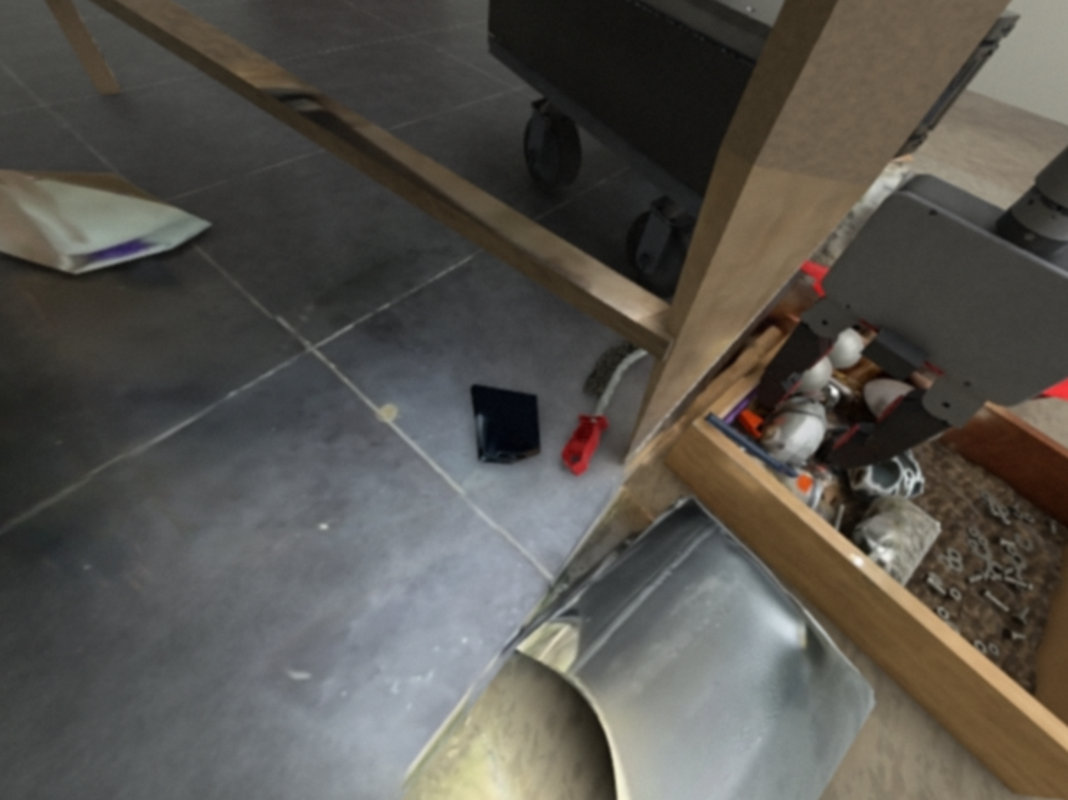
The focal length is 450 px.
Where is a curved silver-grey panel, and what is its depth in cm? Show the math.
Location: (724, 727)
Edges: (617, 794), (810, 616)
Size in pixels = √((810 - 617)² + (794 - 616)²) = 263 px
Actual size ≈ 22.4 cm
Depth = focal length × actual size / size in pixels = 450 × 22.4 / 263 = 38.3 cm
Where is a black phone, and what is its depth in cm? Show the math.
Location: (518, 416)
Edges: (475, 425), (538, 421)
Size in pixels = √((538 - 475)² + (425 - 421)²) = 63 px
Actual size ≈ 7.8 cm
Depth = focal length × actual size / size in pixels = 450 × 7.8 / 63 = 55.7 cm
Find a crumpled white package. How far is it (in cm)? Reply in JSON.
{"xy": [58, 229], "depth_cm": 63.6}
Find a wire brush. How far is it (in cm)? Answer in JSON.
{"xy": [606, 380], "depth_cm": 61.4}
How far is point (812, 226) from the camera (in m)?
0.241
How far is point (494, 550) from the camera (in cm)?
47.4
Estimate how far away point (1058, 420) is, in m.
0.731
